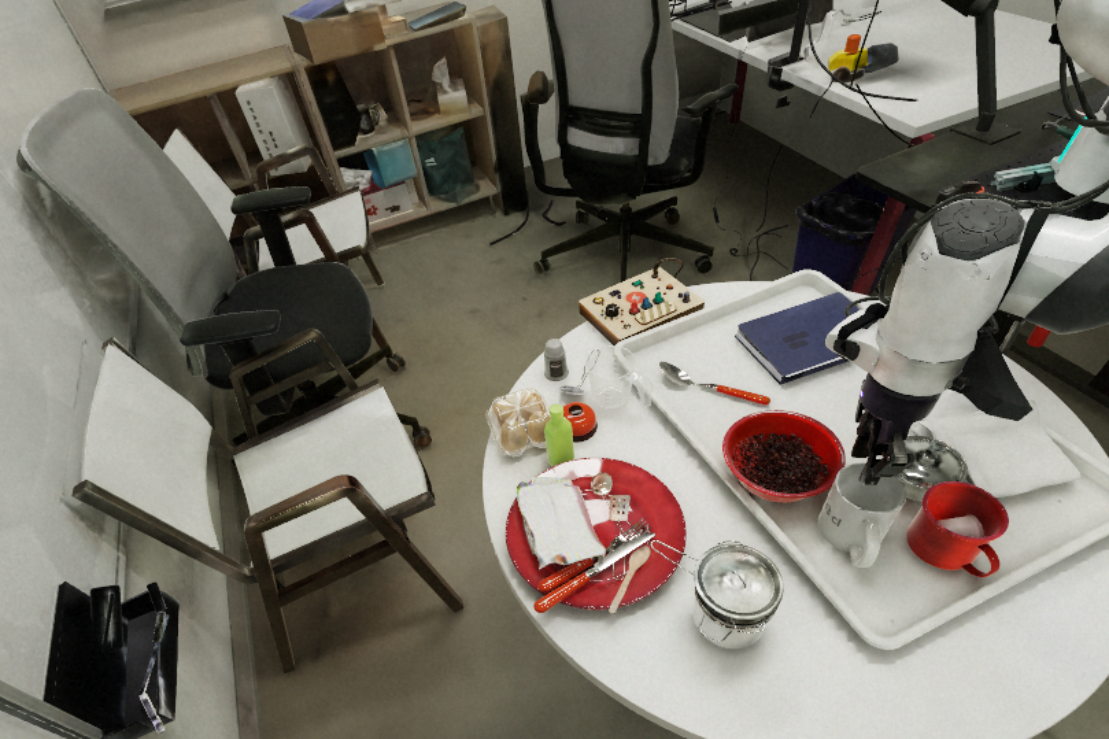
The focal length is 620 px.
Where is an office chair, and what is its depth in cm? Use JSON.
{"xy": [80, 140], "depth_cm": 143.7}
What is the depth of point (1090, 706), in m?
1.326
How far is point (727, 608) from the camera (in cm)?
70.7
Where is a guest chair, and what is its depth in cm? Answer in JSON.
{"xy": [343, 235], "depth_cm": 226.7}
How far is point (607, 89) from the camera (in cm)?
202.9
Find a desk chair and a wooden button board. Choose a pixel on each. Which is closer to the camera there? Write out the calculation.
Desk chair: pixel (625, 103), depth ≈ 202.7 cm
Wooden button board: pixel (605, 311), depth ≈ 118.5 cm
Compare the depths: 118.5 < 202.7
Closer to the camera: wooden button board
